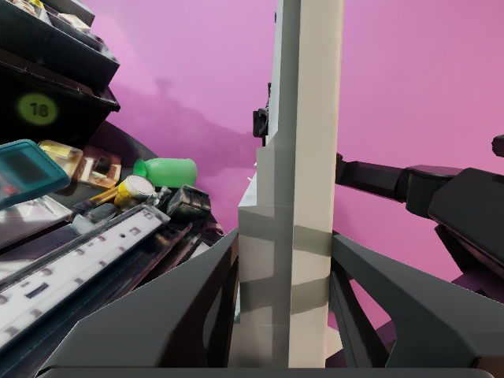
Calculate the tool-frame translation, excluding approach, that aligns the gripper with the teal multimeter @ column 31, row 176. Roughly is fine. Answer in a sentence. It's 11 inches left and 1 inch down in the gripper's frame.
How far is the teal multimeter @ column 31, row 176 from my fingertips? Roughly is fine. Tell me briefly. 13 inches.
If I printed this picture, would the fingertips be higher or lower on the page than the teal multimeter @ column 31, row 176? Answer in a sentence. In the picture, the fingertips appear lower than the teal multimeter @ column 31, row 176.
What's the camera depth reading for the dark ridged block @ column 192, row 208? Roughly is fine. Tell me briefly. Around 19 inches.
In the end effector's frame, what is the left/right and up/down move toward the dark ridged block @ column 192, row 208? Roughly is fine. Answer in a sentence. To center the dark ridged block @ column 192, row 208 on the tool axis, the gripper moves 7 inches left and 7 inches down.
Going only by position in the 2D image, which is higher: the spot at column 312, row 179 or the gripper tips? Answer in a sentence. The spot at column 312, row 179 is higher in the 2D image.
